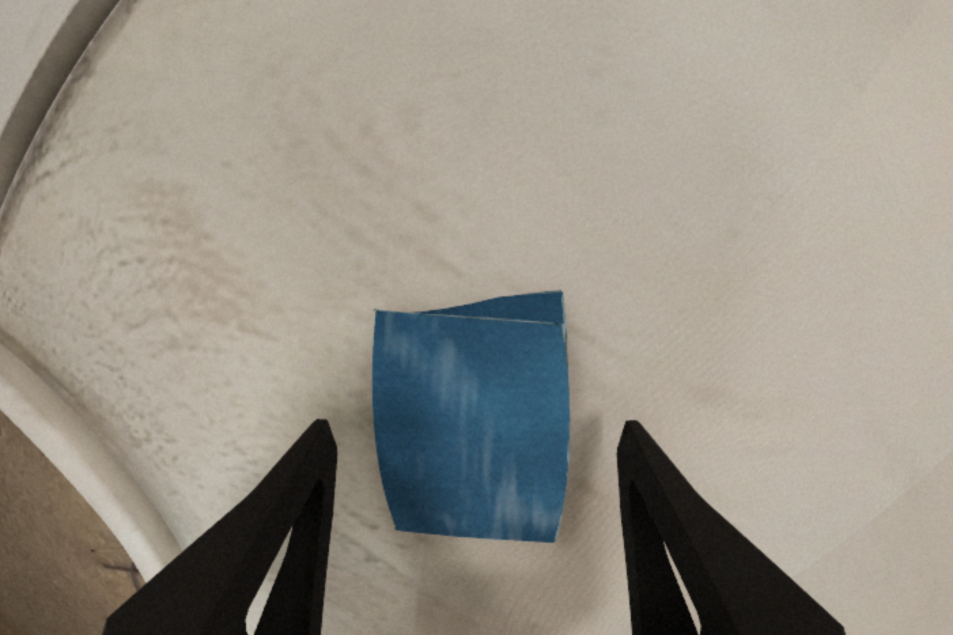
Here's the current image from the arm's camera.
With the gripper as reference, the spot at (278, 449) sits to the left.
In the left-right direction, the blue folded sheet at (439, 412) is displaced from the claw by 1.0 cm to the left.
The approach depth from the fingertips to the blue folded sheet at (439, 412) is about 0.9 cm.
To be level with the spot at (797, 102), the gripper must still advance 5.8 cm.
For the fingers to line up with the spot at (797, 102), the hand should shift 9.3 cm to the right.
